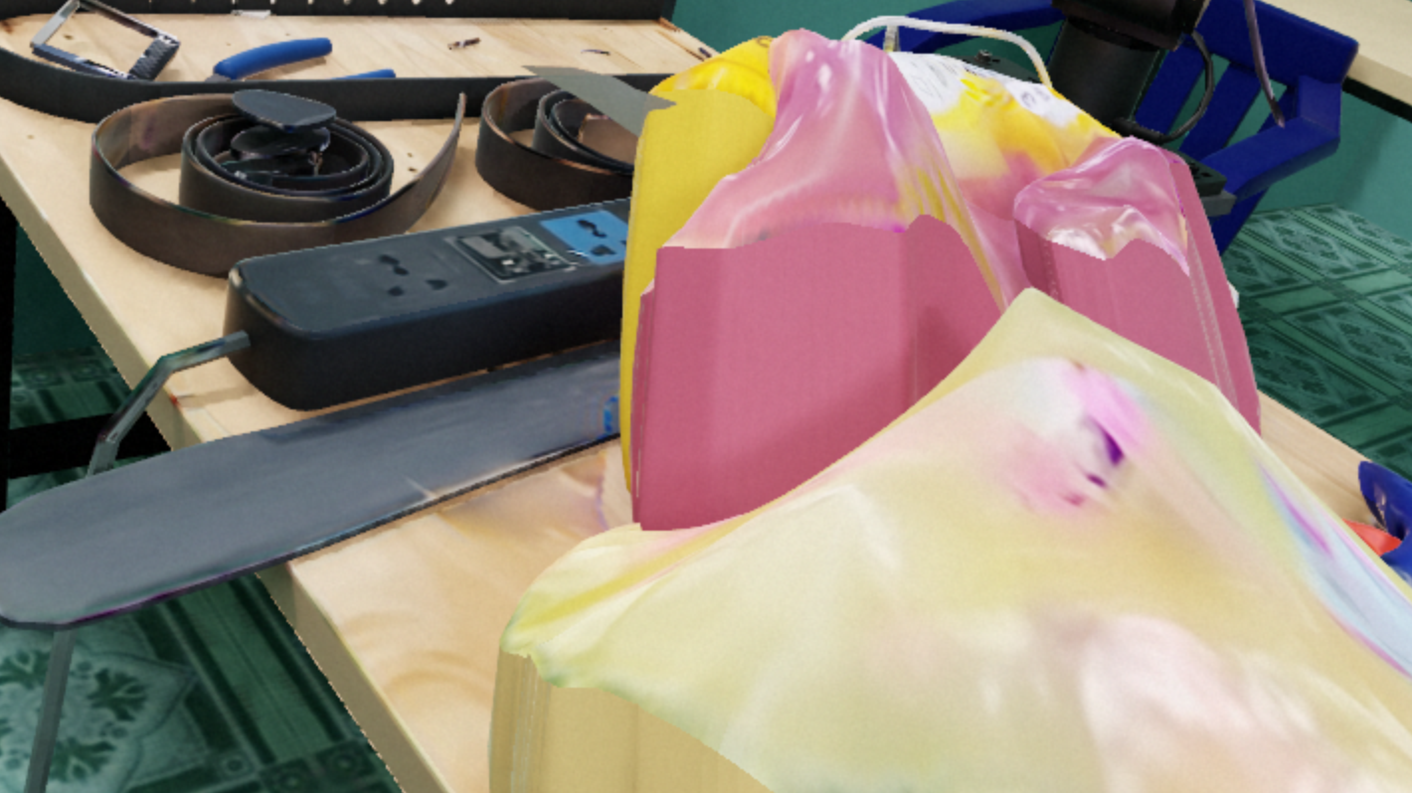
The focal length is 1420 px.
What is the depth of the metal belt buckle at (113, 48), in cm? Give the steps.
Actual size ≈ 6.0 cm
Endpoints: (49, 21), (164, 70)
Size in the image = √((164 − 49)² + (70 − 21)²) = 125 px
Distance = focal length × actual size / size in the image = 1420 × 6.0 / 125 = 68.2 cm
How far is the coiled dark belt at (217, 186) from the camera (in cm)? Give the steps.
Actual size ≈ 14.7 cm
Endpoints: (89, 186), (443, 186)
Size in the image = 443 − 89 = 354 px
Distance = focal length × actual size / size in the image = 1420 × 14.7 / 354 = 59.0 cm
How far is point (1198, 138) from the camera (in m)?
1.58
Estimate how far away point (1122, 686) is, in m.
0.28
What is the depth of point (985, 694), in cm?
27.5
